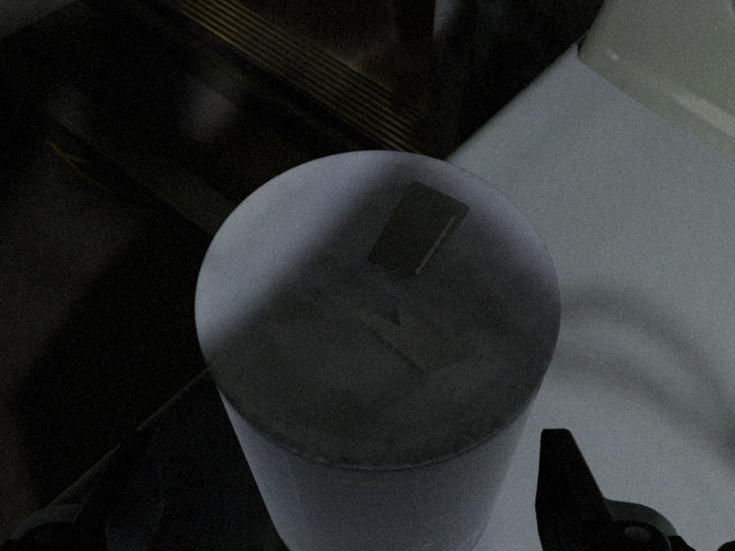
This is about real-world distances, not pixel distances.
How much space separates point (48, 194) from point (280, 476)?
1.45 meters

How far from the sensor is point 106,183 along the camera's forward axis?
1538 millimetres

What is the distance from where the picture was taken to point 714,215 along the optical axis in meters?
0.37

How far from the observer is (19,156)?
157.4 centimetres

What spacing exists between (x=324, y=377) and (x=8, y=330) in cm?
133.0

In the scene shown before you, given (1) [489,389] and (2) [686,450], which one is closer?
(1) [489,389]

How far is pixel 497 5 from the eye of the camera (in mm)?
893

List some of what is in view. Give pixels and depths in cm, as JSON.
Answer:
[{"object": "white canister", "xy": [413, 398], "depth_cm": 18.0}]

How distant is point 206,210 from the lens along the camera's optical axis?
1456 mm

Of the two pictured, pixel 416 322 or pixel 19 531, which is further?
pixel 416 322

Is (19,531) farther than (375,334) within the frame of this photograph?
No

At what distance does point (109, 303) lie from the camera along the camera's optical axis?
1402 mm

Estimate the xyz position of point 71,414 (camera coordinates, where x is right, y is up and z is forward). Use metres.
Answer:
(-0.459, -0.216, 1.298)

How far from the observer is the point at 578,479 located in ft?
0.54

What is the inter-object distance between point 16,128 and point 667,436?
1.55 meters

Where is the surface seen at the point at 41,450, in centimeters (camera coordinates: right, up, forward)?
(-49.3, -26.6, 126.7)

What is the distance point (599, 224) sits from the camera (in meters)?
0.37

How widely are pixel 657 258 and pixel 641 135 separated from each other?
0.230 ft
